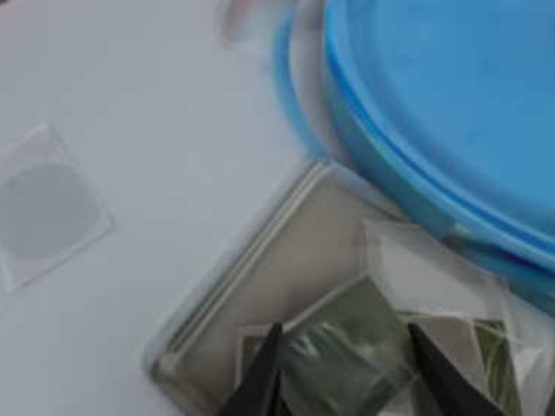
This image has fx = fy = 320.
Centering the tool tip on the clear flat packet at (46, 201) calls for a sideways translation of 17.2 centimeters left.
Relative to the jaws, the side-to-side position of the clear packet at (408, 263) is 3.5 centimeters right.
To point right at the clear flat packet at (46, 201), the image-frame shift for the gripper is up.
